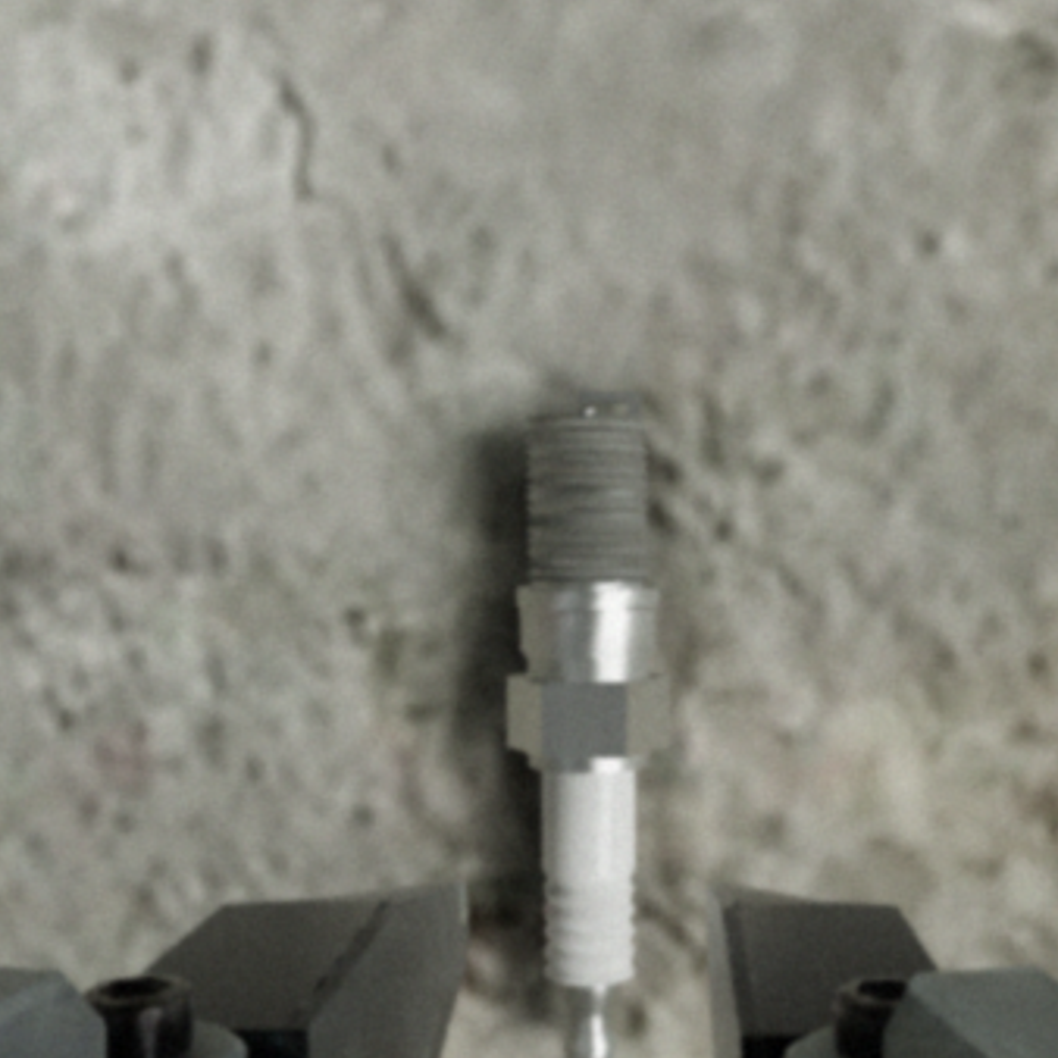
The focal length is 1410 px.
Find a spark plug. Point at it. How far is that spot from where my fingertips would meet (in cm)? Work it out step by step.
Where the fingertips would meet: pixel (587, 916), depth ~ 13.4 cm
Spark plug: pixel (605, 690), depth ~ 15.2 cm
Forward = object depth - fingertip depth = 15.2 - 13.4 = 1.8 cm
Right of the fingertips ~ 0.1 cm
Down from the fingertips ~ -2.0 cm
Total distance = sqrt(forward**2 + right**2 + down**2) = sqrt(1.8**2 + 0.1**2 + (-2.0)**2) = 2.7 cm
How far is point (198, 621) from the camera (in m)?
0.17
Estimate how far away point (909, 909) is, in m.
0.17
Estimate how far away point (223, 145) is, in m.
0.17
